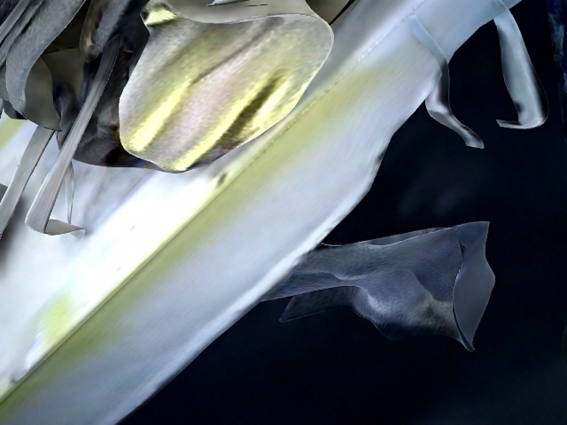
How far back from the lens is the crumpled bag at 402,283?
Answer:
Approximately 0.698 meters
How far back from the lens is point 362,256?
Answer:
Approximately 0.527 meters
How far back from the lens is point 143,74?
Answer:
Approximately 0.325 meters
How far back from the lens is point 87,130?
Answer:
Approximately 0.361 meters
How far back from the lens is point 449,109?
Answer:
Approximately 0.451 meters
